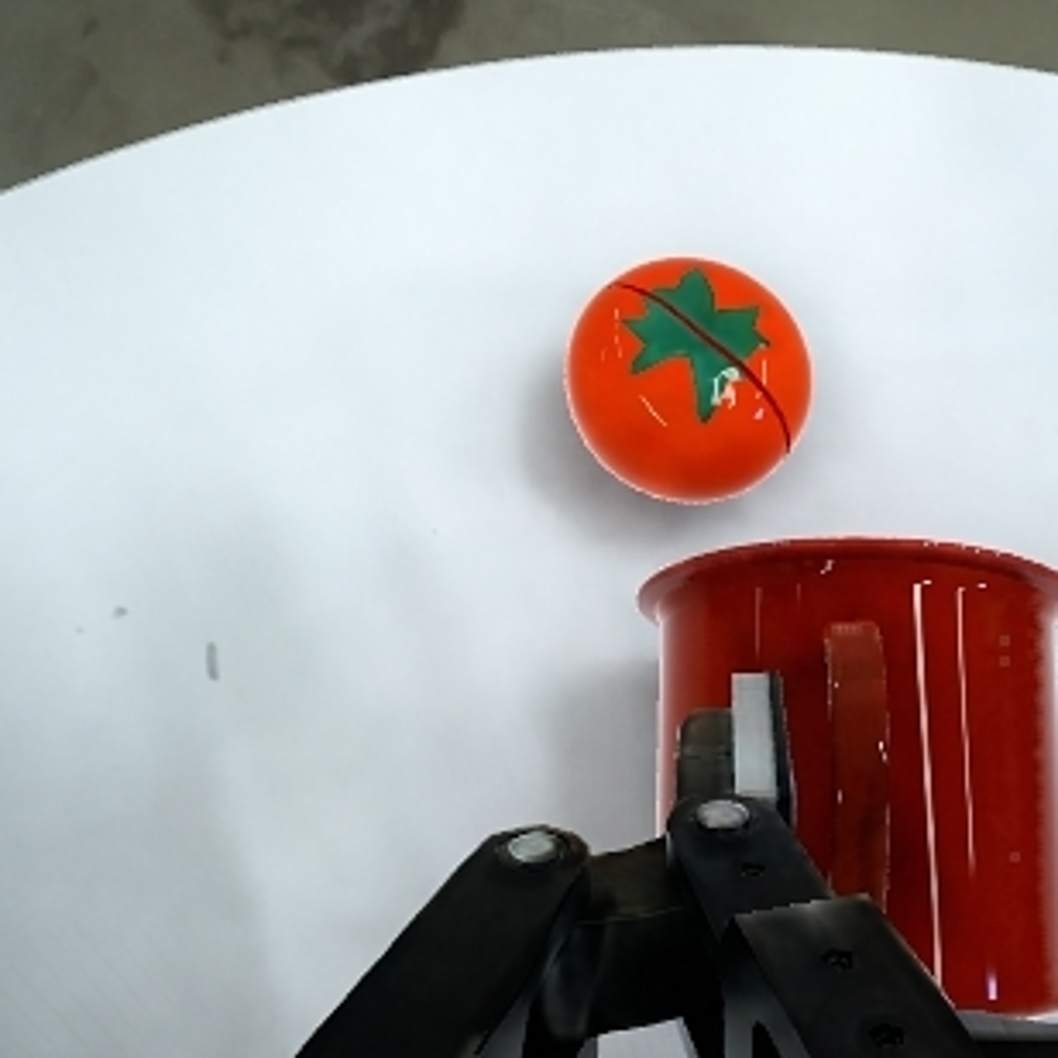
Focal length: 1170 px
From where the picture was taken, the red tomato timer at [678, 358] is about 26.1 cm away.
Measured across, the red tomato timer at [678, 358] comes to 5.7 cm.
